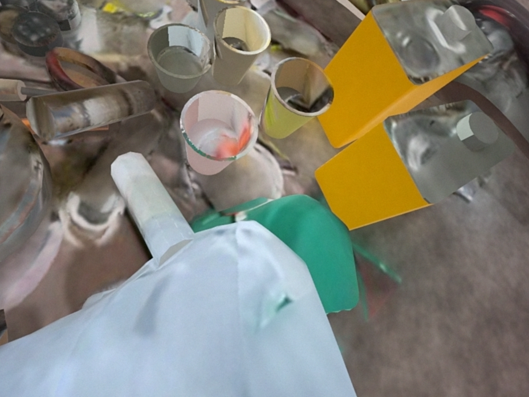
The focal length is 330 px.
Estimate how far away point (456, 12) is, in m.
0.396
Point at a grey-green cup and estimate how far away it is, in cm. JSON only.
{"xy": [175, 67], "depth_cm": 46.4}
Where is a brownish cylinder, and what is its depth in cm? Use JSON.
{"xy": [64, 120], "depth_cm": 31.9}
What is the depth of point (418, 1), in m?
0.414
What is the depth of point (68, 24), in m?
0.458
